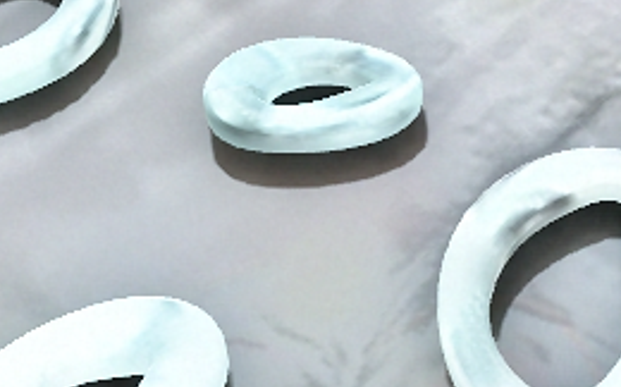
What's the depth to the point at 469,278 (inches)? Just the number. 8
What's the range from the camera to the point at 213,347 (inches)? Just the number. 8
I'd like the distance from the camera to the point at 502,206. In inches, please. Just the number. 9
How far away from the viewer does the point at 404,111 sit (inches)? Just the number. 9
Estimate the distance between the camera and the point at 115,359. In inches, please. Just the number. 8
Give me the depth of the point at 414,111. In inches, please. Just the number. 9
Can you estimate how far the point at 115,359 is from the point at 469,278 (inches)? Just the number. 2
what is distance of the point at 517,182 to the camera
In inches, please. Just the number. 9
